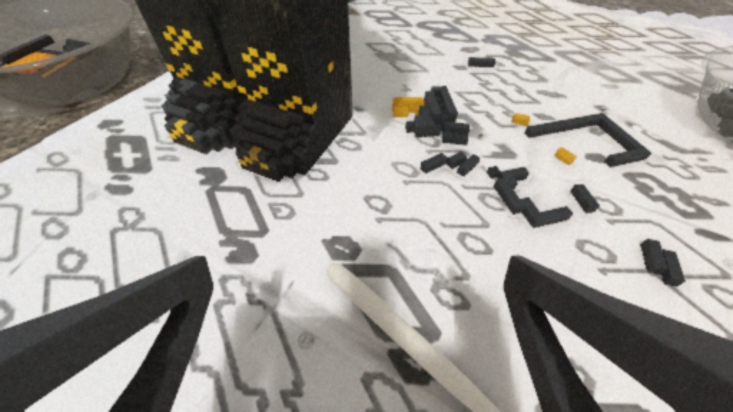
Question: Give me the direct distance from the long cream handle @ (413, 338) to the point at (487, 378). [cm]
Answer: About 4.3cm.

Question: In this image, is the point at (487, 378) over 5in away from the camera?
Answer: Yep.

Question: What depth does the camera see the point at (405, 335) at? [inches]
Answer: Around 6.8in.

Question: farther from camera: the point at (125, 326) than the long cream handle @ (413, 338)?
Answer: Nope.

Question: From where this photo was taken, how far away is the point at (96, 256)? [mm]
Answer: 216mm or so.

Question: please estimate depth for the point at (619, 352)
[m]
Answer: 0.063m, roughly.

